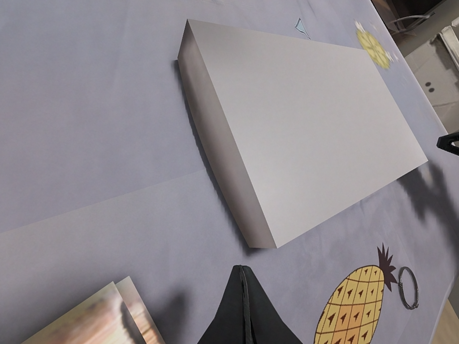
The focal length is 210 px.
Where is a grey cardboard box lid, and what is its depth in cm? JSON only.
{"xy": [258, 128], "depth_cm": 15.9}
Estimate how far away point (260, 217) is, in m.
0.139
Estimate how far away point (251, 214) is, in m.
0.146
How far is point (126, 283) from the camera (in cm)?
11.3
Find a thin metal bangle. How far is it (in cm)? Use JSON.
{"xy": [400, 285], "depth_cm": 23.8}
